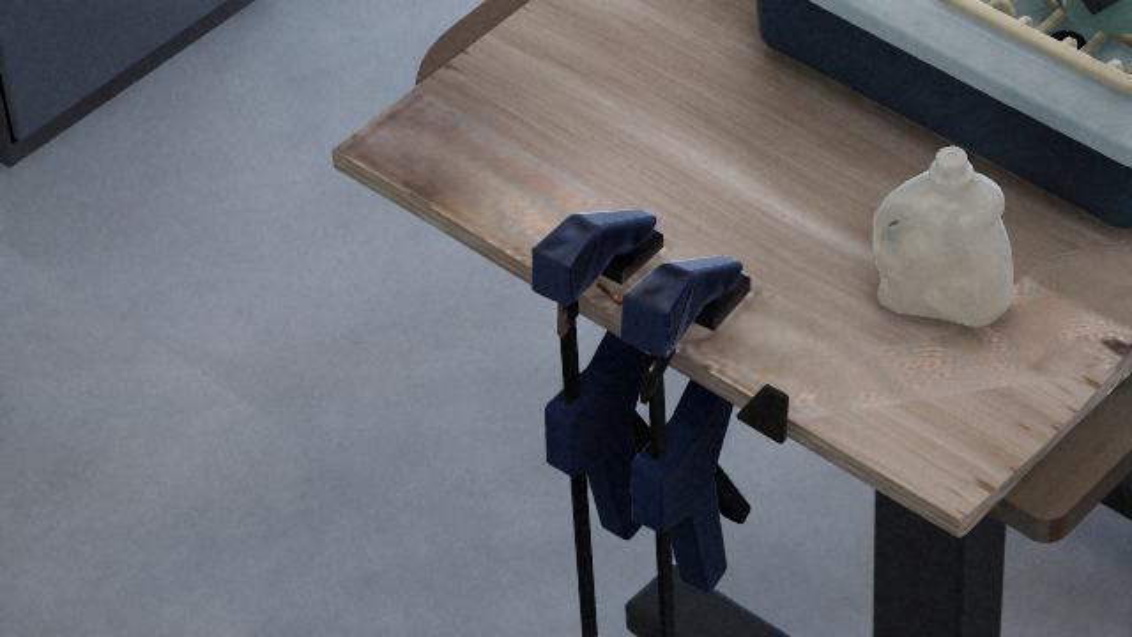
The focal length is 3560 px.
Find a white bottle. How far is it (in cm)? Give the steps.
Pixel: (961, 275)
Edges: (874, 242), (1006, 234)
Size in the image = sqrt((1006 - 874)^2 + (242 - 234)^2) = 132 px
Physical size ≈ 6.0 cm
Distance = focal length * physical size / size in the image = 3560 * 6.0 / 132 = 161.8 cm
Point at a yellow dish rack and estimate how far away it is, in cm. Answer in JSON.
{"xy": [989, 11], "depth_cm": 164.3}
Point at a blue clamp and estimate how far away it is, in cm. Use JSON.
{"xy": [673, 505], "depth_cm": 167.1}
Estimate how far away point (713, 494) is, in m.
1.71
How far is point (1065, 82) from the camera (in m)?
1.61
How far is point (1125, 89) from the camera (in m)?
1.61
